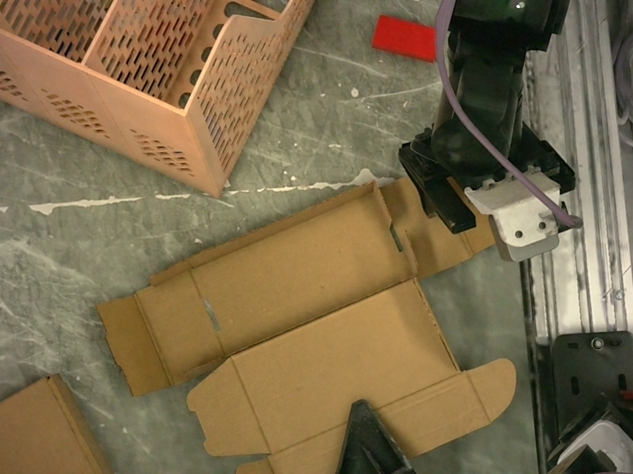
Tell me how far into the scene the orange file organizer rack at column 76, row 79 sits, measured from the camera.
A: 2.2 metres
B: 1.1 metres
B
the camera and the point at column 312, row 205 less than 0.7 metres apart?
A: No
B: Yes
A
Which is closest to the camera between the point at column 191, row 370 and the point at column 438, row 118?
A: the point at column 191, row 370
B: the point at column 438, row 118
B
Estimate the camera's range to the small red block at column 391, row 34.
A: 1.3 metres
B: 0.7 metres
A
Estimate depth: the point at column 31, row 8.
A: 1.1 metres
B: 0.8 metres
A
